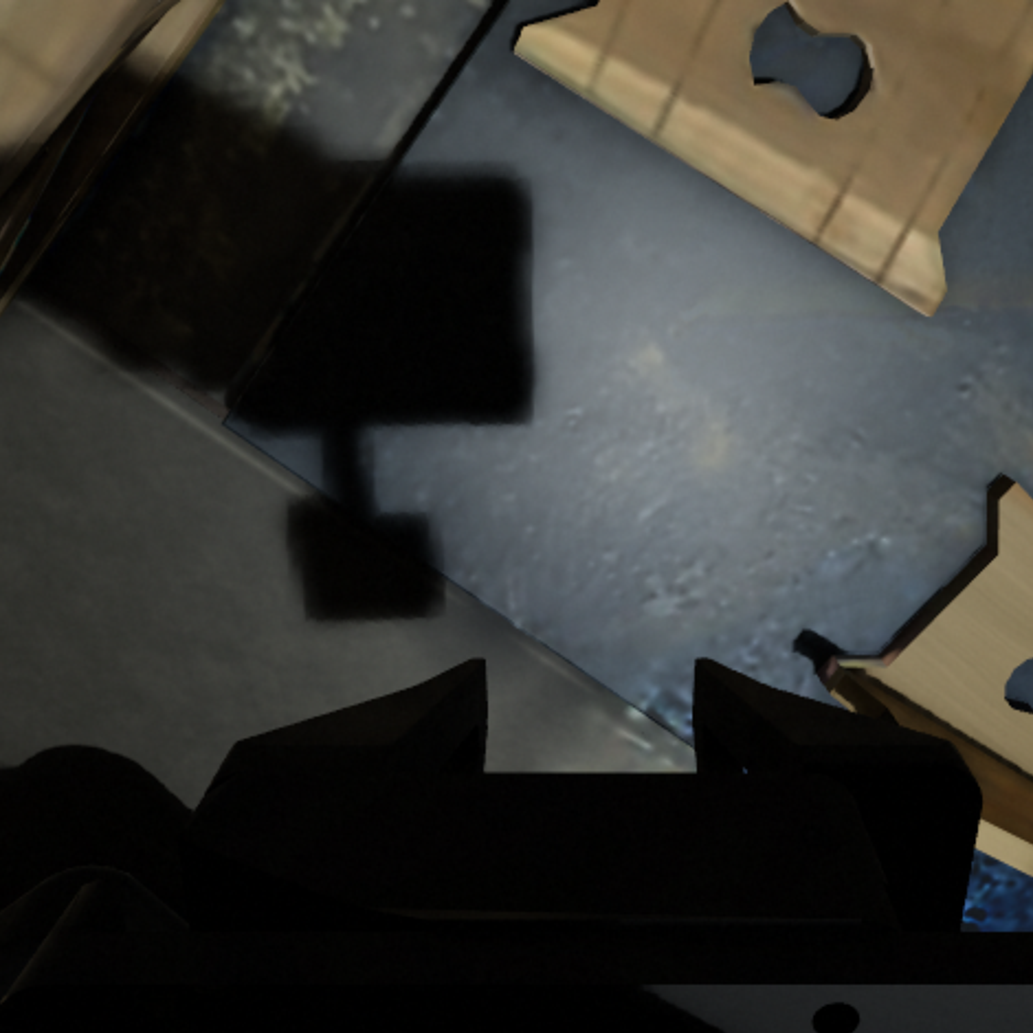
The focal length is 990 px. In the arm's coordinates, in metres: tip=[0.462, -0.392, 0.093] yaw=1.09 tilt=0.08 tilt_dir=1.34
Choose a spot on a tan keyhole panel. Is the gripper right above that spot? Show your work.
Tan keyhole panel: at (935, 58)
Spot straight below the gripper: (549, 448)
Error right in the image ≈ 0.118 m
Error up in the image ≈ 0.124 m
Image right, in the arm's axes = (cos(yaw), sin(yaw)) = (cos(1.09), sin(1.09)) = (0.462, 0.887)
Image up, in the arm's axes = (-sin(yaw), cos(yaw)) = (-0.887, 0.462)
Move = error right × image right + error up × image up = 0.118 × (0.462, 0.887) + 0.124 × (-0.887, 0.462) = (-0.055, 0.162) m
Target = tip + move = (0.462, -0.392) + (-0.055, 0.162) = (0.407, -0.230) m
Distance to move = √((-0.055)² + 0.162²) = 0.171 m
Lined up (within 0.02 m)? 0.171 ≥ 0.02, so no
